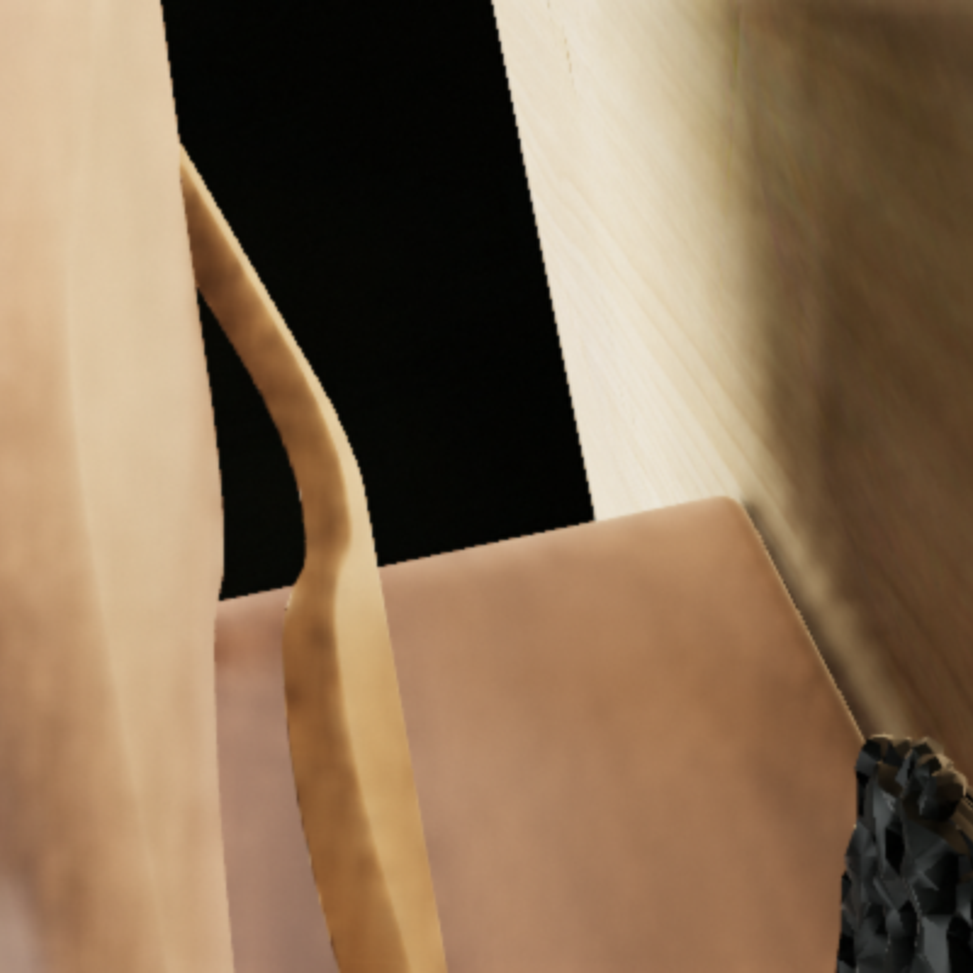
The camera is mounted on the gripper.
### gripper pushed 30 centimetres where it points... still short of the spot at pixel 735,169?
nope

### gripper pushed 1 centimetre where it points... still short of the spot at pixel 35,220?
yep

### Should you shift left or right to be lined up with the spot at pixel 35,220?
From what I can see, left.

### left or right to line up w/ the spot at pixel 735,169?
right

